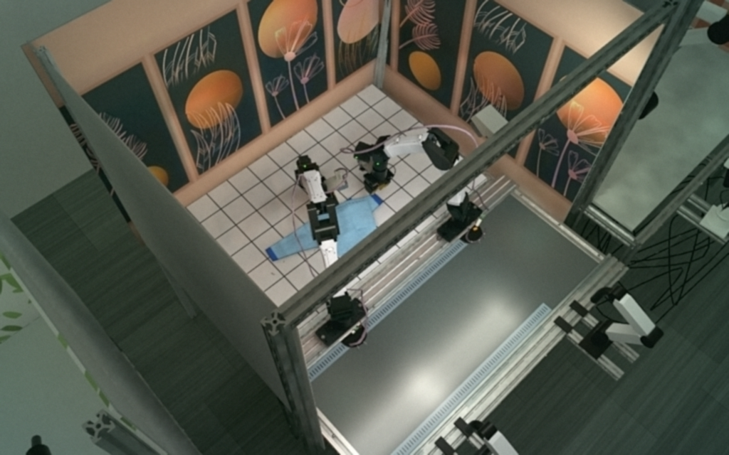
**Question:** How much distance separates the camera from the surface at 337,184?
**Answer:** 2.30 metres

**Question:** From the camera, how far is the surface at 300,158?
**Answer:** 2.26 metres

**Question:** Which is the far one, the surface at 282,134 or the surface at 636,293?
**Answer:** The surface at 636,293

**Question:** quick q: the surface at 555,382 under 7 metres from the cam? (yes/no)
**Answer:** Yes

**Question:** camera distance: the surface at 231,252 less than the surface at 343,91? (yes/no)
**Answer:** Yes

**Question:** Can you measure the surface at 343,91 to the surface at 636,293?
**Answer:** 1.75 metres

**Question:** how far apart the surface at 282,134 and the surface at 231,252
**Answer:** 0.58 metres

